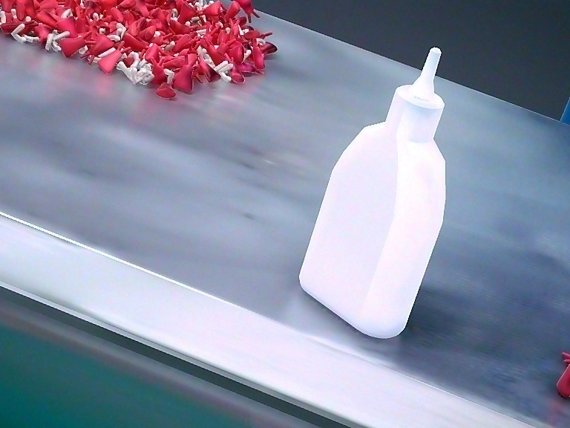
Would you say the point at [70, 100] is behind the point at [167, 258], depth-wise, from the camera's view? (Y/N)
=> Y
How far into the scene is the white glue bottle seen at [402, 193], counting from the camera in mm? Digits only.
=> 484
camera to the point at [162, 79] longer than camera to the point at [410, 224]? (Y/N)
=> Y
